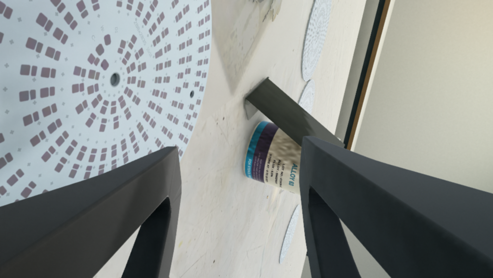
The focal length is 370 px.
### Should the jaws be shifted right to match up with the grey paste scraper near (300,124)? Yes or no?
Yes

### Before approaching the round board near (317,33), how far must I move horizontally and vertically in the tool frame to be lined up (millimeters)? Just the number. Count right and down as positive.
[94, 59]

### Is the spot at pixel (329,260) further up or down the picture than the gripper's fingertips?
Down

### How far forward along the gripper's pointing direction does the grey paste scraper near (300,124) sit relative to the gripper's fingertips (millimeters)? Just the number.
184

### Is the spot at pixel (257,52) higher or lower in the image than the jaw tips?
Higher

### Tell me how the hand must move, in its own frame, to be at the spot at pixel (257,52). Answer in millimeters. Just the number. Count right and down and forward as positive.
[11, 28, 203]

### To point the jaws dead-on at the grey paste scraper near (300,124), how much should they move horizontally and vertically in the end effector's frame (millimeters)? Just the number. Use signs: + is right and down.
[46, 83]

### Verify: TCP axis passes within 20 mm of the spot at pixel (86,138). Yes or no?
No

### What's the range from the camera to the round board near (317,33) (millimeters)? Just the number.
474

